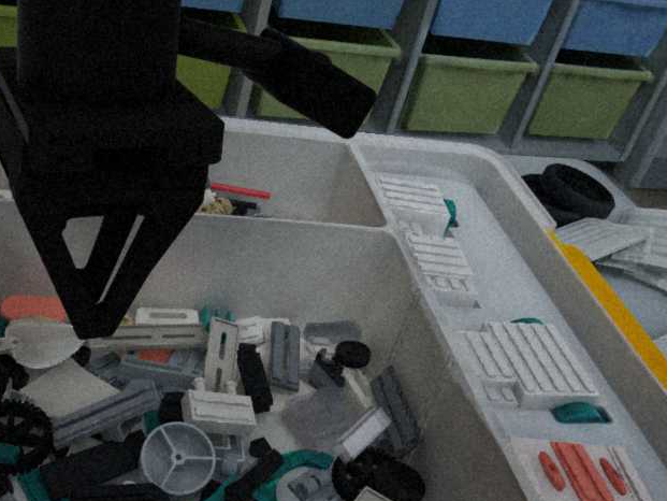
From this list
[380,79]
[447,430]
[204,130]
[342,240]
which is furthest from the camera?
[380,79]

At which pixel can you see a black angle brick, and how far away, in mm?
(130, 498), 338 mm

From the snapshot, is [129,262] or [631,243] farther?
[631,243]

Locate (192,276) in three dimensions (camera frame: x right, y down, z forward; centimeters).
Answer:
(-7.4, 1.4, 43.8)

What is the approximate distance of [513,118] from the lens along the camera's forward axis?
2.06m

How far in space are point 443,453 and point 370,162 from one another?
0.21 metres

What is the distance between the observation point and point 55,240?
0.29 meters

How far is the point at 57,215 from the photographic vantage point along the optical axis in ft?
0.92

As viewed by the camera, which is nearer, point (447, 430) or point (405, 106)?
point (447, 430)

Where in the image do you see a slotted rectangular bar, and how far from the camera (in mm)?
[215,341], 426 mm

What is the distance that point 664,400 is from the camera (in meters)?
0.40

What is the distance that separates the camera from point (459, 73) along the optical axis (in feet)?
6.20

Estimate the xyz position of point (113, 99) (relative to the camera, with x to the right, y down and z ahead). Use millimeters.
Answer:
(-74, -51, 277)

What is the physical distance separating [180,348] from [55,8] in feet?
0.68

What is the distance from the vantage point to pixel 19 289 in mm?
415

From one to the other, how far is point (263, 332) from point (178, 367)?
65 mm

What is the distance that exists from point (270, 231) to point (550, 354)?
14.9 cm

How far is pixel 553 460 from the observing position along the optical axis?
35.6 cm

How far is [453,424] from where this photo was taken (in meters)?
0.38
